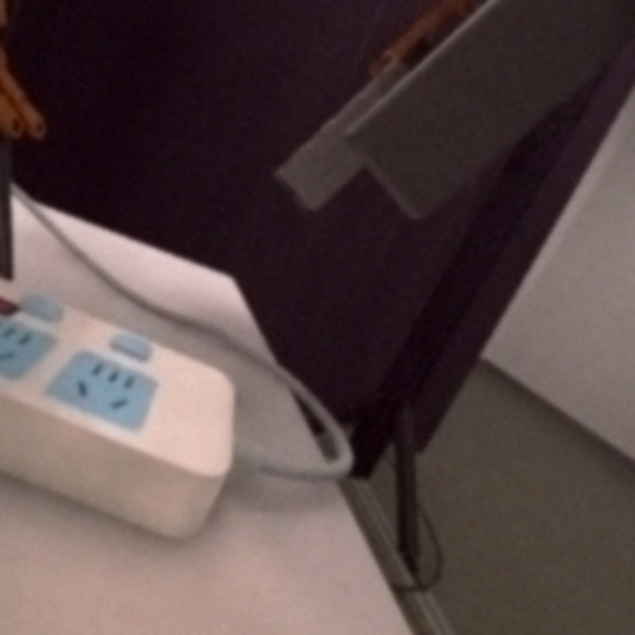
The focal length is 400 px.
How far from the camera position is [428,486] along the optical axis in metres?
1.763

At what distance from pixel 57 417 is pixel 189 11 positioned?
1.216 m

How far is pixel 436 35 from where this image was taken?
1272mm

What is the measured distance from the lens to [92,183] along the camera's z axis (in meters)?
0.965

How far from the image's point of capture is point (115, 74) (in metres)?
0.874

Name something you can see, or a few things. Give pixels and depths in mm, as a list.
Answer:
- white power strip [118,449]: 121 mm

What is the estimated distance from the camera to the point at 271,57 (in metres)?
1.023

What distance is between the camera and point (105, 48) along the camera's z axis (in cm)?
83.5

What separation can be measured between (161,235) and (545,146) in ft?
3.671

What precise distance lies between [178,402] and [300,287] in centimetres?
124.9

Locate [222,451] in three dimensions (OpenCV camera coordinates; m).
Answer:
(-0.038, 0.044, 0.143)

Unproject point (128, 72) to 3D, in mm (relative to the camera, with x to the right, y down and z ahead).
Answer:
(-526, -663, 891)

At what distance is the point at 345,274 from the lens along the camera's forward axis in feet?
4.792

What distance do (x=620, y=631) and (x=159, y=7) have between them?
225.3 cm

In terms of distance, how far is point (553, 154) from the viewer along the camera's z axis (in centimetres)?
124.8
